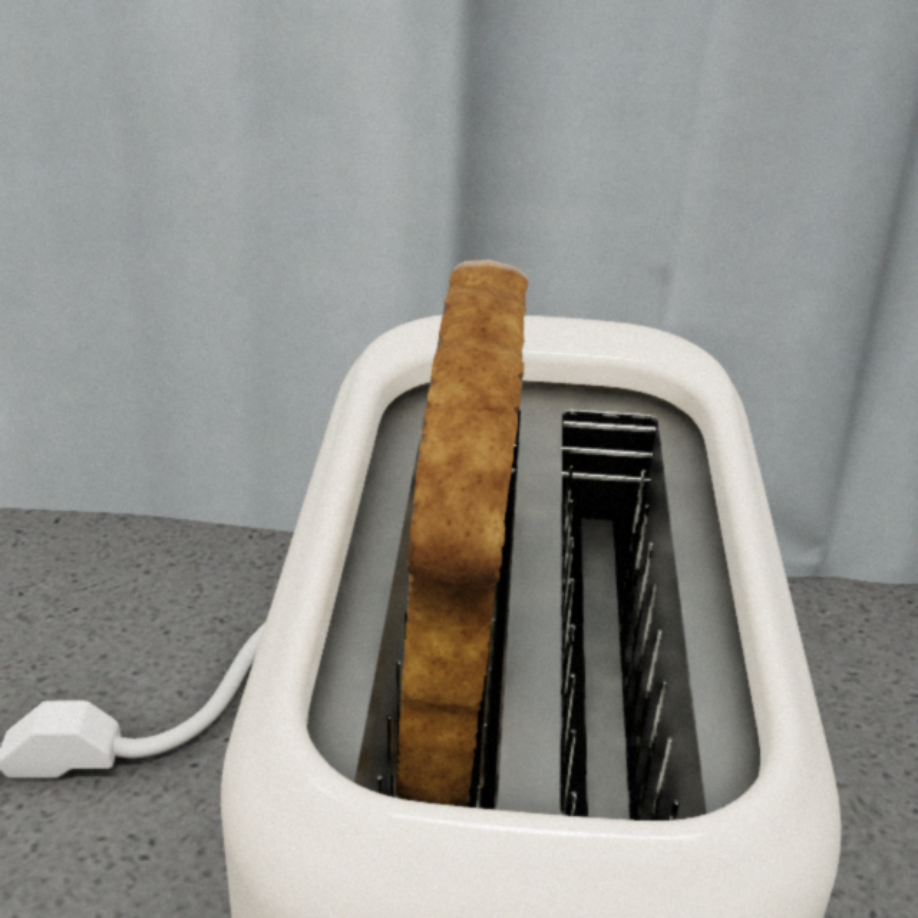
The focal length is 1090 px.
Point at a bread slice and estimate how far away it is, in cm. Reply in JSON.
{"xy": [484, 343], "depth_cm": 21.7}
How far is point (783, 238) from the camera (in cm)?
42.3
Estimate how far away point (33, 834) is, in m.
0.37
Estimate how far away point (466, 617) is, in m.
0.22
